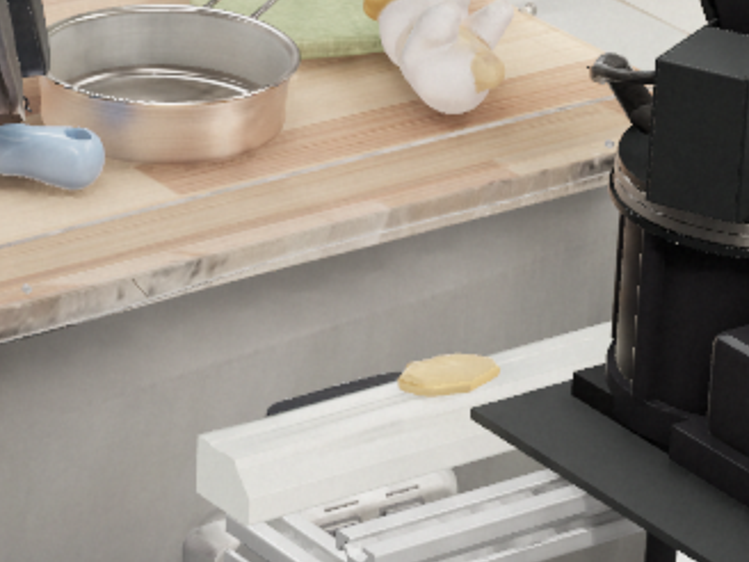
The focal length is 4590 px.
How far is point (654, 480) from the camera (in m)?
1.413
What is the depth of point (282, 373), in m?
1.623
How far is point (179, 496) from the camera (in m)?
1.618
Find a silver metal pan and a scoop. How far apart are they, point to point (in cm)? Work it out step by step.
Silver metal pan: at (145, 58), depth ~ 170.7 cm
Scoop: at (58, 145), depth ~ 160.1 cm
Offset in the image plane ~ 4.6 cm
Depth offset = 170.7 - 160.1 = 10.6 cm
Straight-line distance = sqrt(offset in the image plane**2 + depth offset**2) = sqrt(4.6**2 + 10.6**2) = 11.6 cm
